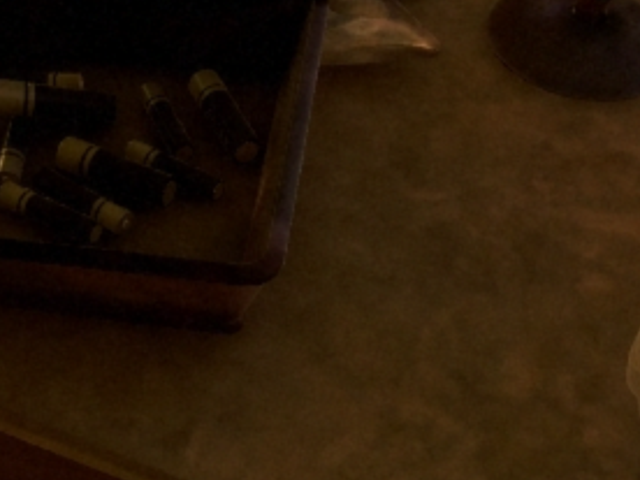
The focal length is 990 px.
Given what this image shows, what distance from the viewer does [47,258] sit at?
323 mm

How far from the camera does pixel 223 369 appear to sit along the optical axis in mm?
359

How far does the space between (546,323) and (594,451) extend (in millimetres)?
57

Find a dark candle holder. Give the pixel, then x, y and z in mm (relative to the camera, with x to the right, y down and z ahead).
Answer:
[569, 52], at (119, -89, 481)

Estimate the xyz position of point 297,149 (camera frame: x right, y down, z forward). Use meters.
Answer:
(-0.008, -0.033, 0.364)

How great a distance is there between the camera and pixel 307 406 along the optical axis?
13.81 inches

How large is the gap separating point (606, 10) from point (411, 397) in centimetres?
24.6

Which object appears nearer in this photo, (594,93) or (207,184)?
(207,184)

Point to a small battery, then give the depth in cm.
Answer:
(195,179), 40.1 cm

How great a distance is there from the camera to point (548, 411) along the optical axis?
1.170ft

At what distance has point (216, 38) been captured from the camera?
1.470ft

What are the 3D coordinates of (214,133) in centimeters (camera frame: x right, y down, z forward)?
(-4.6, -4.6, 43.3)

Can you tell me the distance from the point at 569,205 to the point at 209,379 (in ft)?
0.579

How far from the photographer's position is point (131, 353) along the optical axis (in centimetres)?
36.1

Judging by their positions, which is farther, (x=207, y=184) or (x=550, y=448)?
(x=207, y=184)

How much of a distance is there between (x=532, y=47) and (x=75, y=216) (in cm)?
23.7

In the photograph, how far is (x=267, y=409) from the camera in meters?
0.349

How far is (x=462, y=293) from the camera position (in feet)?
1.284

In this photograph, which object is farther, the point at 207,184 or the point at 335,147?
the point at 335,147
